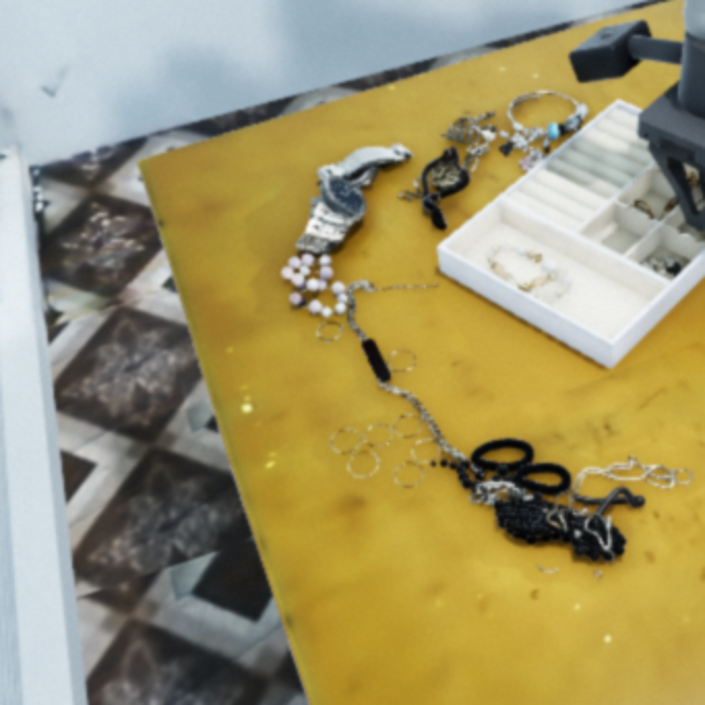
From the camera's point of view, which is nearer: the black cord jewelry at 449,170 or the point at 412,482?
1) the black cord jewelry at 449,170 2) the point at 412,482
2) the point at 412,482
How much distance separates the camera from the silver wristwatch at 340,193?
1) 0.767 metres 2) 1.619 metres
1) 0.767 metres
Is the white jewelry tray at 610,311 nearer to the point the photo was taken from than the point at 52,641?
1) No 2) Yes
2) Yes
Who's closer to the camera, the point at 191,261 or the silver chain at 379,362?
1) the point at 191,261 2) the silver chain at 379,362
2) the silver chain at 379,362
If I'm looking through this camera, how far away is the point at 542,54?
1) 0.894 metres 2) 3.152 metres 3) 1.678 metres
1) 0.894 metres
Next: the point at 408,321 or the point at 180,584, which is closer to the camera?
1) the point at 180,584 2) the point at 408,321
2) the point at 408,321
